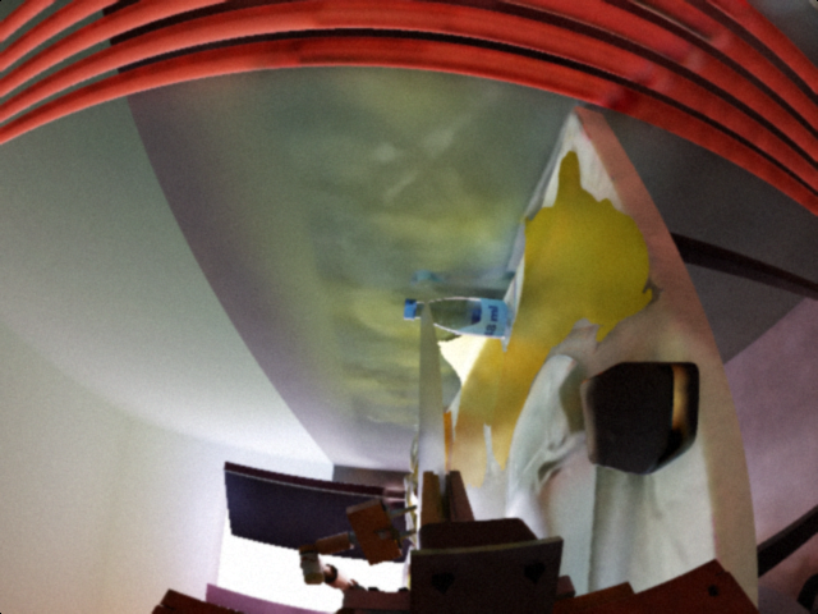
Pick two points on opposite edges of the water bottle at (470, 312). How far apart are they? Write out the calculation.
True size ≈ 5.7 cm
Edge pixels: (468, 336), (472, 296)
Size in pixels = √((472 - 468)² + (336 - 296)²) = 40 px
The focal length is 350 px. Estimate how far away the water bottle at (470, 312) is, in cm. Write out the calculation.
Distance = focal length · true size / size in pixels = 350 · 5.7 / 40 = 49.9 cm
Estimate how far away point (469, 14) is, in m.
0.206
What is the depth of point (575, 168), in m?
0.291
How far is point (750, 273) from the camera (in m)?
0.327
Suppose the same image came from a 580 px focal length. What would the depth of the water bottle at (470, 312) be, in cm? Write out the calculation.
Distance = focal length · true size / size in pixels = 580 · 5.7 / 40 = 82.7 cm
